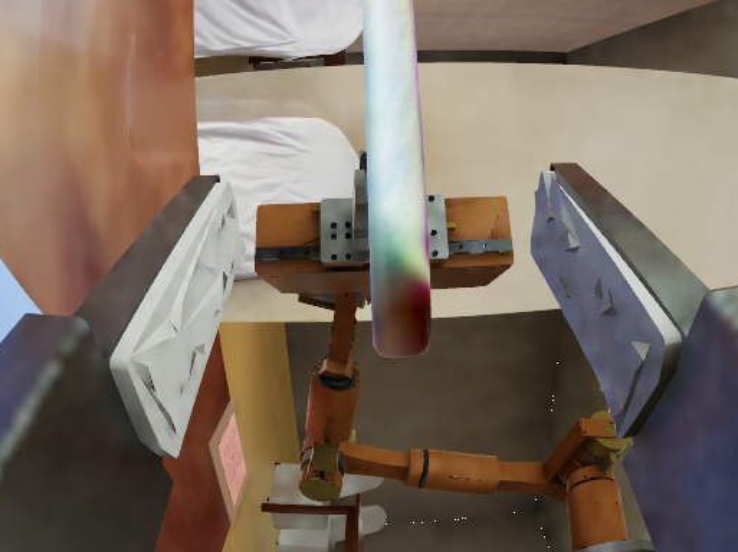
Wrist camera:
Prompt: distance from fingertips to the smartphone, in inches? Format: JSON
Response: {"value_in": 1.0}

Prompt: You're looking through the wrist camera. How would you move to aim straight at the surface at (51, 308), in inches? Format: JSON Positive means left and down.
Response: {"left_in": 8.1, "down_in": 5.4}

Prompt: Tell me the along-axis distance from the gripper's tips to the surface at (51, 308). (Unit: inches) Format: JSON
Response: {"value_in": 5.2}

